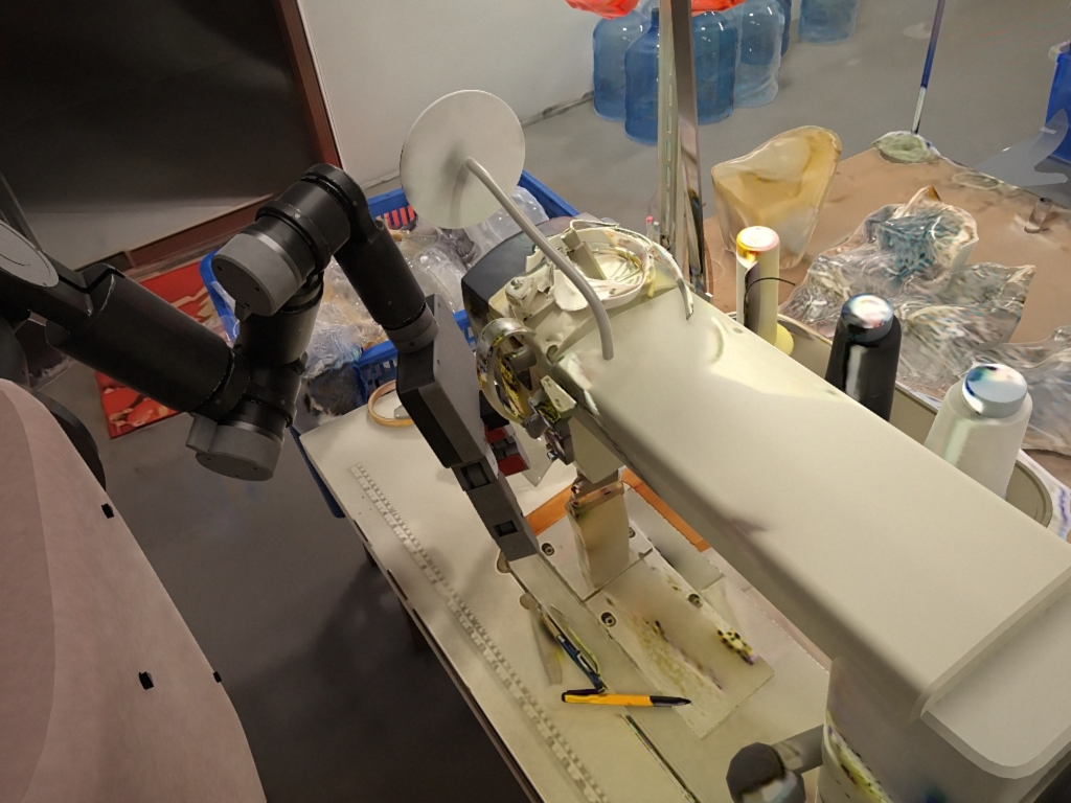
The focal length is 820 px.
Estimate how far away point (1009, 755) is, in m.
0.381
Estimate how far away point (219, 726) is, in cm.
43.7
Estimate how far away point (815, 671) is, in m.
0.798
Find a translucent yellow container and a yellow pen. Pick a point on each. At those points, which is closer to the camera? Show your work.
Translucent yellow container: at (805, 163), depth ≈ 127.2 cm
Yellow pen: at (597, 698), depth ≈ 81.2 cm
Comparison: 81.2 < 127.2
Closer: yellow pen
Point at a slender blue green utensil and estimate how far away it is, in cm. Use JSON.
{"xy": [590, 674], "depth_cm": 83.5}
